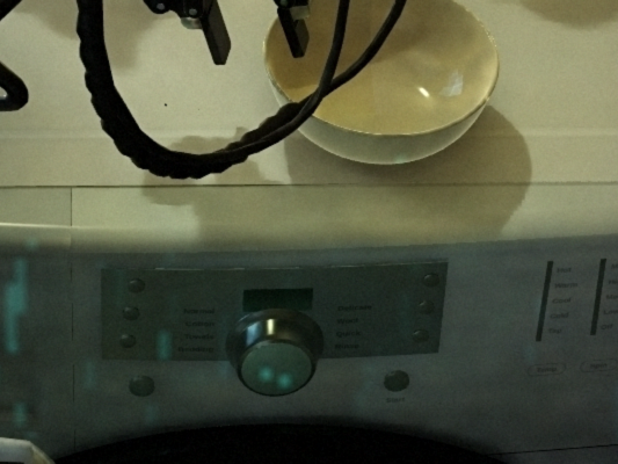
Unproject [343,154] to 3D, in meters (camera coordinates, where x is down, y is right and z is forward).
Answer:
(-0.046, 0.021, 1.450)

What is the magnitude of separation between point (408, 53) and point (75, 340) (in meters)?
0.275

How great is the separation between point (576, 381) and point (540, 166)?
0.143 metres

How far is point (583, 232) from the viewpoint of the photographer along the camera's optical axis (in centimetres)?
145.6

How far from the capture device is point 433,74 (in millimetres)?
1521

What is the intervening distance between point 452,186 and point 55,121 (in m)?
0.246

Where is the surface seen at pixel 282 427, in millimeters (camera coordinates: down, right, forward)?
(121, -16, 1508)

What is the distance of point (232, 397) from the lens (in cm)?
150.5

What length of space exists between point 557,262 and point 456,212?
0.068m

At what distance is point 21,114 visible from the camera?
1.498 meters

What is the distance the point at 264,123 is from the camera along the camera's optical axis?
3.982 ft

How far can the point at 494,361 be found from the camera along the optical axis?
1508 millimetres

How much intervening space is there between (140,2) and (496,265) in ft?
0.990

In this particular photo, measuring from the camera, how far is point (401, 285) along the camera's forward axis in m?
1.454

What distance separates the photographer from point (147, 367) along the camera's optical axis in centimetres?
148.4

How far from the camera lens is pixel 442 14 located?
1.516 metres

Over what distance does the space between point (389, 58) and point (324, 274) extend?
0.166 m

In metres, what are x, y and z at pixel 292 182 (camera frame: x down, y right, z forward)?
(-0.030, -0.010, 1.466)
